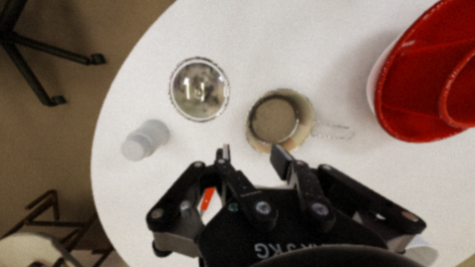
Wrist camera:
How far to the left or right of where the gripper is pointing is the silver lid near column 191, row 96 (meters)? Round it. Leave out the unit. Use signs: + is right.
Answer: -0.07
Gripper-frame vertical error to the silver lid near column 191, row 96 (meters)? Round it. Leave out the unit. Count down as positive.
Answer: -0.05
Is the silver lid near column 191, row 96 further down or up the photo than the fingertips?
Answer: up
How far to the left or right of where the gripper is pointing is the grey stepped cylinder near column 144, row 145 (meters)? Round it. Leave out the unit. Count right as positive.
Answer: -0.13
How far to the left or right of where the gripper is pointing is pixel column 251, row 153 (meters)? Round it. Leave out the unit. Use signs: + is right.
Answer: 0.02
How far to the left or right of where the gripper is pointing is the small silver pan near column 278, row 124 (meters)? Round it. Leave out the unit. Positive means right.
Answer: 0.06
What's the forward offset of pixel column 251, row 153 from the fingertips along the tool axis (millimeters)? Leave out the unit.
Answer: 82
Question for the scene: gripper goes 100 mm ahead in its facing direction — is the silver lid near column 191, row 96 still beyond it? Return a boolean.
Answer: false
